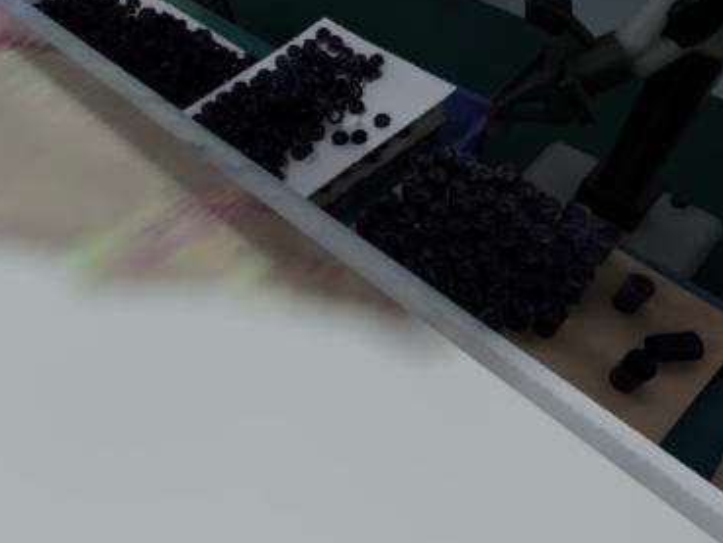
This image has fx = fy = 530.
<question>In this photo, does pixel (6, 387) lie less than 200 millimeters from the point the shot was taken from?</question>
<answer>no</answer>
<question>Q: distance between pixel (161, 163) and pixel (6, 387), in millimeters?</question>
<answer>roughly 191 millimeters</answer>
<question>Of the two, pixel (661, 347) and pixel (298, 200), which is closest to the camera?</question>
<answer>pixel (298, 200)</answer>
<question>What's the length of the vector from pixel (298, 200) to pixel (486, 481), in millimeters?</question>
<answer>roughly 230 millimeters</answer>
